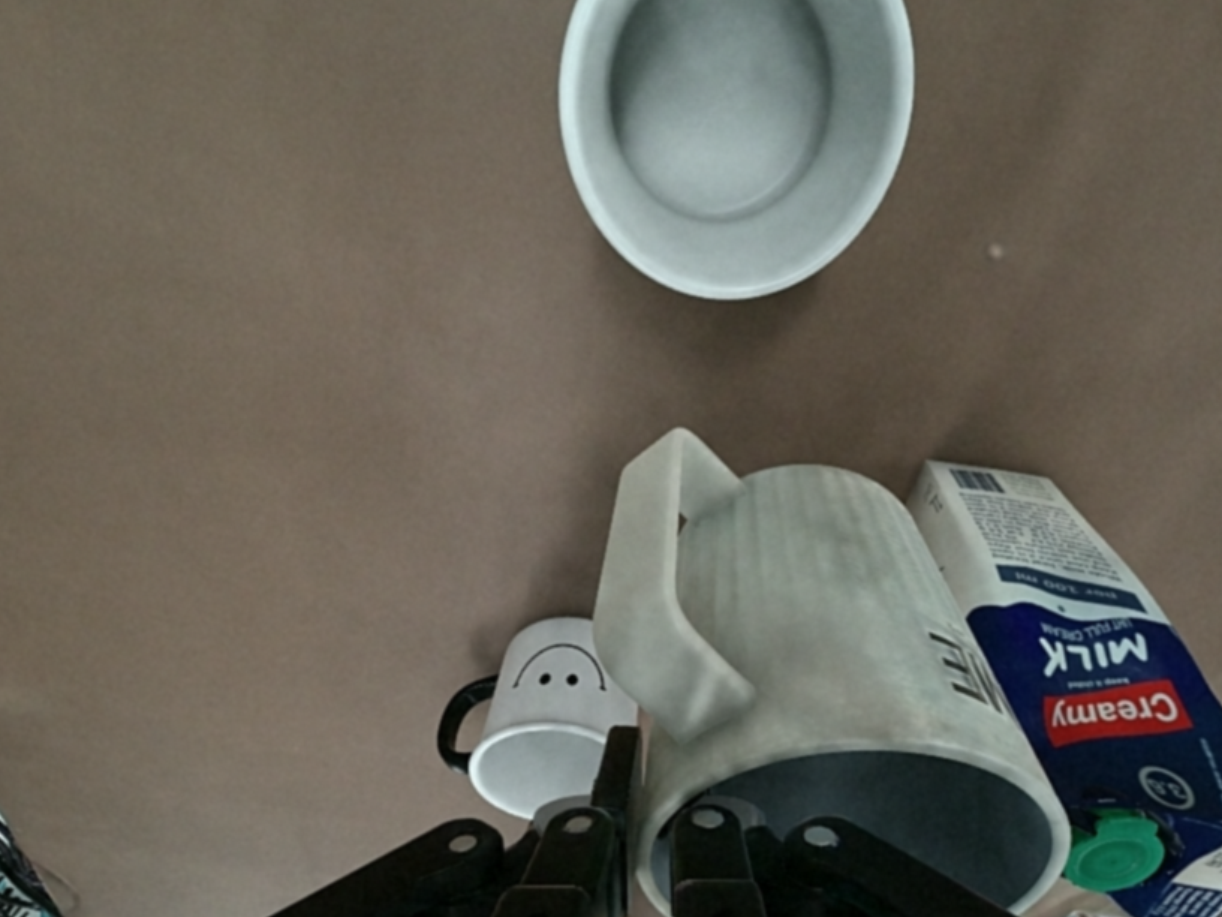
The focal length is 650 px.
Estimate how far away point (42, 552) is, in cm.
37.9
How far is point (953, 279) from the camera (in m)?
0.292
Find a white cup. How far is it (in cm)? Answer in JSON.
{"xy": [668, 78], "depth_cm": 24.3}
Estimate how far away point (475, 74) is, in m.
0.245
